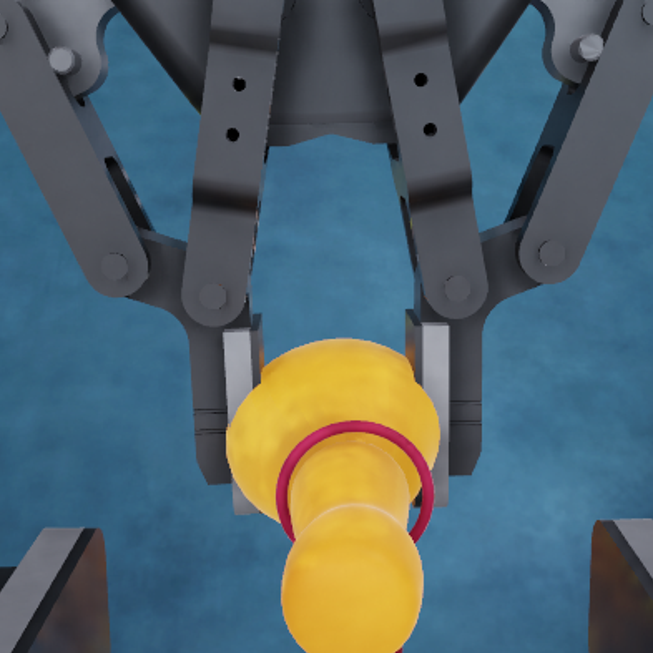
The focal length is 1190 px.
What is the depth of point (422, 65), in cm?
21.3
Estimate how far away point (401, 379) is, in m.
0.226
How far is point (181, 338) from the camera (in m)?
0.520
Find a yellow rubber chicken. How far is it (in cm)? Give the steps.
Position in the image: (291, 439)
Edges: (252, 501), (433, 501)
Size in pixels = 433 - 252 = 181 px
True size: about 3.4 cm
Distance = focal length * true size / size in pixels = 1190 * 3.4 / 181 = 22.4 cm
